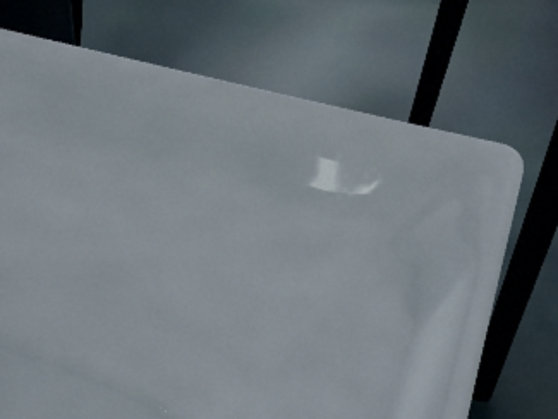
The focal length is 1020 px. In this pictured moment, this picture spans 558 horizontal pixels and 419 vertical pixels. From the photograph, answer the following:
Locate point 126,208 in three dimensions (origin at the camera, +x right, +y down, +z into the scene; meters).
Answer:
(-0.049, 0.000, 0.323)

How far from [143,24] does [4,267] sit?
1314mm

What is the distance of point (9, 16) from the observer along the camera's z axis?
93.3cm

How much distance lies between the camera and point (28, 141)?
343 mm

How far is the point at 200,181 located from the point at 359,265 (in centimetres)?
6.1

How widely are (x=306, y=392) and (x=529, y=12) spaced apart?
5.192ft

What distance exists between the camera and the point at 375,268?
31.0cm

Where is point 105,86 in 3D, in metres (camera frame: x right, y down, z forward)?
(-0.059, -0.042, 0.344)

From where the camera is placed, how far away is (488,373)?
936mm

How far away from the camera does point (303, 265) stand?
1.015ft

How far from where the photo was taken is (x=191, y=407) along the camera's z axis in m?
0.267

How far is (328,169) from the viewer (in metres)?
0.327

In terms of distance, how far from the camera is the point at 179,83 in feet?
1.123

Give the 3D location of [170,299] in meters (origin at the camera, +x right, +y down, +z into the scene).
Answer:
(-0.032, 0.026, 0.295)

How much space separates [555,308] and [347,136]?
2.654 feet

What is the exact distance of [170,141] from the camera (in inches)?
13.27

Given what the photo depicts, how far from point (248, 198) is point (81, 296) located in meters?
0.065
